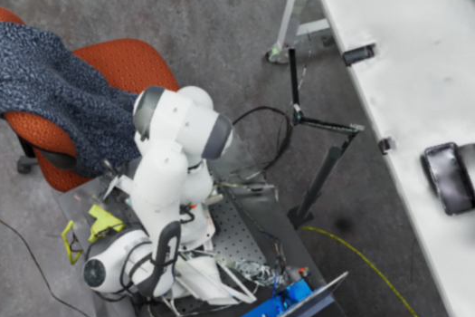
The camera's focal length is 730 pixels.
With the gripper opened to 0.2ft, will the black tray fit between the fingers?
no
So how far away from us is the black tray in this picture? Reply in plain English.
The depth is 7.7ft.
